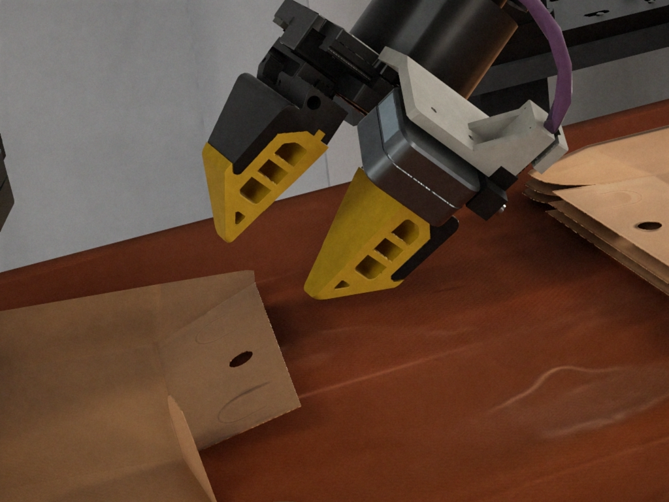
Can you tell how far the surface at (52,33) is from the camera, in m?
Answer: 2.38 metres
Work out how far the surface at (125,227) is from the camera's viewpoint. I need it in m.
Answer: 2.48 metres
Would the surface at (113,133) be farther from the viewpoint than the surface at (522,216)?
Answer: yes
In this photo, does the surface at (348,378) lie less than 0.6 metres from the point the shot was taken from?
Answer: no
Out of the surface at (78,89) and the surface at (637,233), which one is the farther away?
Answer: the surface at (78,89)
